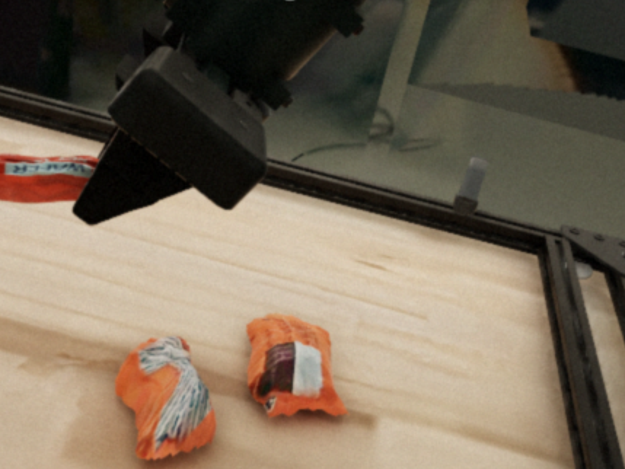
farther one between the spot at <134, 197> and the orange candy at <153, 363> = orange candy at <153, 363>
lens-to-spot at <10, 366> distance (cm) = 50
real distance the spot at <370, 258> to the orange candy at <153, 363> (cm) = 23
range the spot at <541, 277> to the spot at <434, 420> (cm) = 21
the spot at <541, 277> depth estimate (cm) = 70
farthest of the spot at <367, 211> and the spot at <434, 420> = spot at <367, 211>
